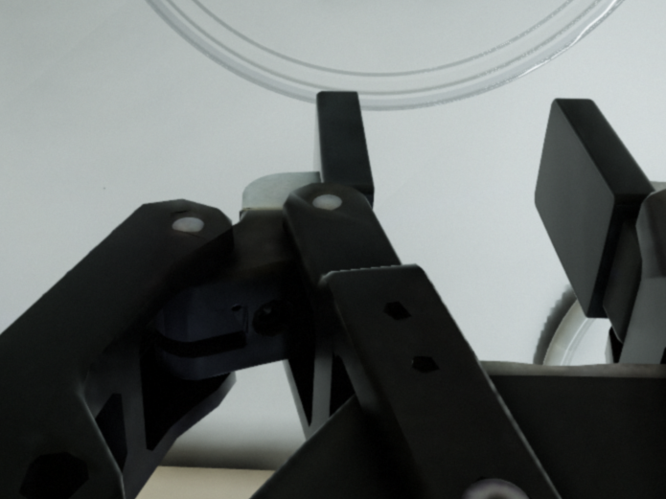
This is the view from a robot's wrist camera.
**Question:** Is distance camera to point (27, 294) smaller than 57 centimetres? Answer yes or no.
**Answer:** Yes

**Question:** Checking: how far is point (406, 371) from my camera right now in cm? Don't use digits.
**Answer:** Nine centimetres

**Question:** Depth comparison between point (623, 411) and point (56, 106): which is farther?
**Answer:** Point (56, 106)

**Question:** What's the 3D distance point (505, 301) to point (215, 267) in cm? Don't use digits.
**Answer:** Twenty centimetres

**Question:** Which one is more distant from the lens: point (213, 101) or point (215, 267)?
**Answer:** Point (213, 101)

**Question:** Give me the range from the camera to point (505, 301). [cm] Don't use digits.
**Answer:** Thirty centimetres

